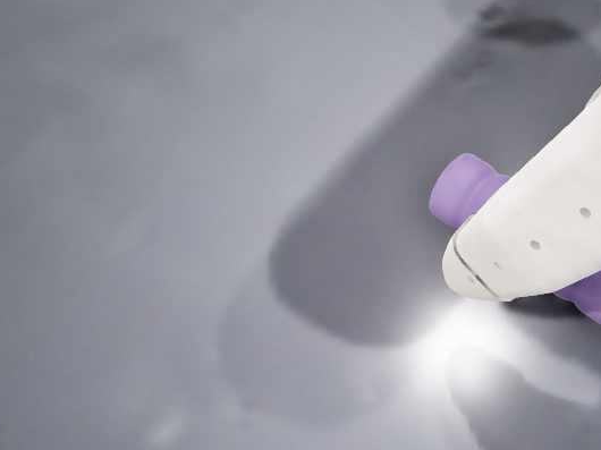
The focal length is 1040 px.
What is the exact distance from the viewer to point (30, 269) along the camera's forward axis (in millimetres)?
195

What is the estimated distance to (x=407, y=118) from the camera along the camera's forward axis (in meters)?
0.199

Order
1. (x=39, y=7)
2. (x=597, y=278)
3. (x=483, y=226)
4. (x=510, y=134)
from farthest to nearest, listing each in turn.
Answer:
(x=39, y=7), (x=510, y=134), (x=597, y=278), (x=483, y=226)

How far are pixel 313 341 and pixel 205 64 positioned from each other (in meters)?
0.065

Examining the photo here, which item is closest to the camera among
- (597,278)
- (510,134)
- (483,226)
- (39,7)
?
(483,226)

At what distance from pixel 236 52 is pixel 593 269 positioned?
4.14 inches

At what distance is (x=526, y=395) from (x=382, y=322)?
0.090ft

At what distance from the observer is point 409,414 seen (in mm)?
172

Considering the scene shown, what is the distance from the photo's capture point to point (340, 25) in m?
0.212

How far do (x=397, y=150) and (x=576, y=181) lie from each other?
0.076 meters

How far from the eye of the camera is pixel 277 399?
17.7 cm

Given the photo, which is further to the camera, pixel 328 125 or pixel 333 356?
pixel 328 125

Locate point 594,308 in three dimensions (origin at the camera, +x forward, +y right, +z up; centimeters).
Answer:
(16.7, 4.8, -1.4)

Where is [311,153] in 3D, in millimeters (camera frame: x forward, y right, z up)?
(198, 2, 14)

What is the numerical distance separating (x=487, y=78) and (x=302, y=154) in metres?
0.039

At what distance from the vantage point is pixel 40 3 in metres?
0.225

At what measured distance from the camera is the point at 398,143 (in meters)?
0.197

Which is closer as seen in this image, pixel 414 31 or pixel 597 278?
pixel 597 278

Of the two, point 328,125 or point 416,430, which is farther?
point 328,125

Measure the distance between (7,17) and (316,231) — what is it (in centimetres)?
8.8

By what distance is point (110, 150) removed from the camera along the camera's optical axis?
20.5cm

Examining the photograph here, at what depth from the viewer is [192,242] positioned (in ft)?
0.633

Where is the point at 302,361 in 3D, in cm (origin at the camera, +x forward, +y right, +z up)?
(17.9, 0.0, -2.3)
